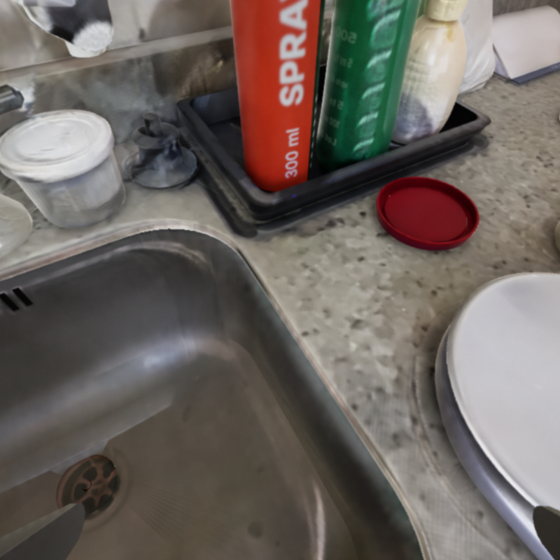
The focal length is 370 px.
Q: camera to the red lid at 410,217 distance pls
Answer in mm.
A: 299 millimeters
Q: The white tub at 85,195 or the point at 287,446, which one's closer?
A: the white tub at 85,195
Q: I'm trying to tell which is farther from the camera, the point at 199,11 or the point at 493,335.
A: the point at 199,11
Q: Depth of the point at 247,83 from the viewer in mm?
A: 239 millimeters
